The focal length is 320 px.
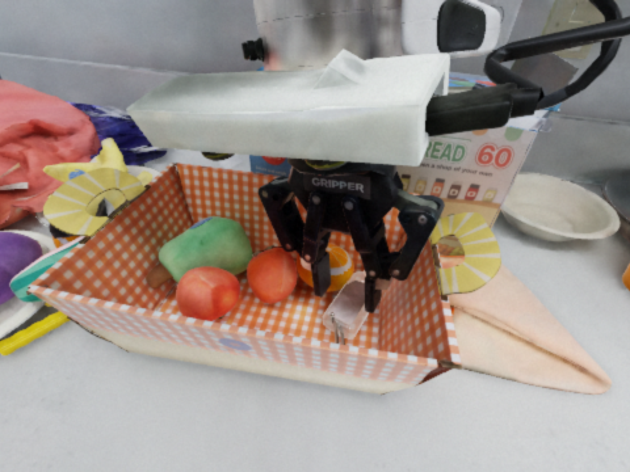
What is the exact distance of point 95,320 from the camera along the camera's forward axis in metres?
0.223

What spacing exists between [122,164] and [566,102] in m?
0.656

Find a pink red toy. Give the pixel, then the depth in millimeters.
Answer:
[208, 295], 259 millimeters

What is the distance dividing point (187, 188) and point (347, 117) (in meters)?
0.286

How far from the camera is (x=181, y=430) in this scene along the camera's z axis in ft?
0.775

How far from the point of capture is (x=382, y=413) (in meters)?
0.247

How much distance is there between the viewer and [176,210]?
335 mm

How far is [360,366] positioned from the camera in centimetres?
19.1

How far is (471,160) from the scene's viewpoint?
304 mm

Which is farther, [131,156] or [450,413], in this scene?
[131,156]

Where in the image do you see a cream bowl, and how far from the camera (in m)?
(578,214), 0.438 m

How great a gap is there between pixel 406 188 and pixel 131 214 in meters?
0.265

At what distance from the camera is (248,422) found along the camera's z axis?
241 millimetres

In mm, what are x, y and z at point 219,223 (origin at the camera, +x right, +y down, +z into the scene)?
(-90, -12, 305)

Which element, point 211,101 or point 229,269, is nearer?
point 211,101

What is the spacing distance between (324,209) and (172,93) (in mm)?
120

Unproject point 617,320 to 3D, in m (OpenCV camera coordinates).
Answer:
(0.312, 0.087, 0.318)

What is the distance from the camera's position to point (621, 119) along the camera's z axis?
48.3 centimetres
